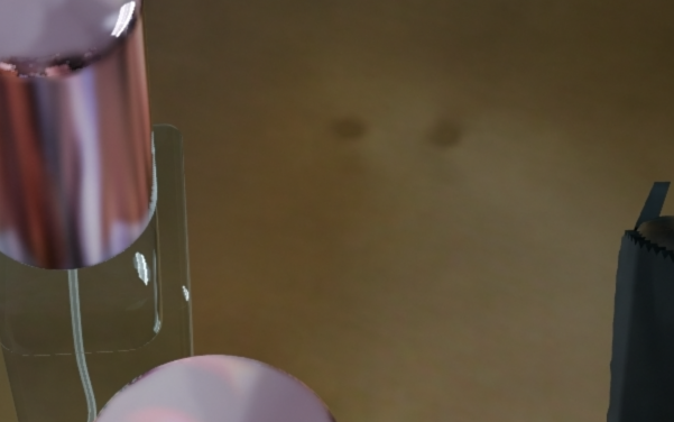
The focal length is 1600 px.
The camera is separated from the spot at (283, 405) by eleven centimetres.
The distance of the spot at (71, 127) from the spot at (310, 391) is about four centimetres.
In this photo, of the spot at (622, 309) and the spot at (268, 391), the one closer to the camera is the spot at (622, 309).
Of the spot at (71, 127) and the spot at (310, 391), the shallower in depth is the spot at (310, 391).
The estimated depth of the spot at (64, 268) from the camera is sixteen centimetres.
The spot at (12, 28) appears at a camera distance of fourteen centimetres.
